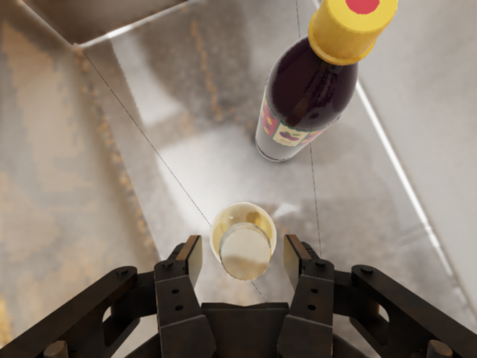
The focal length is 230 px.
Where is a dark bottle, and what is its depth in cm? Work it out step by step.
Position in the image: (301, 109)
Endpoints: (265, 84), (334, 122)
Apparent size = √((334 − 265)² + (122 − 84)²) = 79 px
True size ≈ 5.6 cm
Depth = focal length × true size ÷ apparent size = 230 × 5.6 ÷ 79 = 16.3 cm
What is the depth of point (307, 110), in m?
0.148
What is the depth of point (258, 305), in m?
0.082
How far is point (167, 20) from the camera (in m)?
0.346
